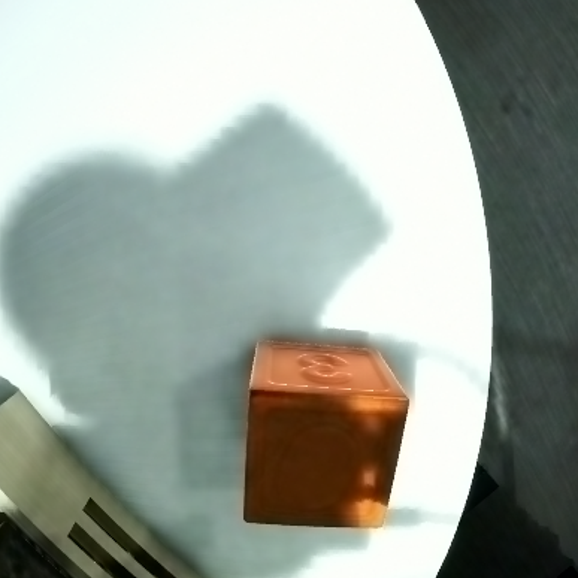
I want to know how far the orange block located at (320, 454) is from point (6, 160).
Just about 183 millimeters.
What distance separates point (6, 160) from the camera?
Point (6, 160) sits about 177 millimeters away.
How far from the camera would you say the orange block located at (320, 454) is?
Around 144 millimeters.
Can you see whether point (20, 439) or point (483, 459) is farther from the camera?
I think point (483, 459).
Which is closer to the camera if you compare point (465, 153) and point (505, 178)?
Point (465, 153) is the nearer one.
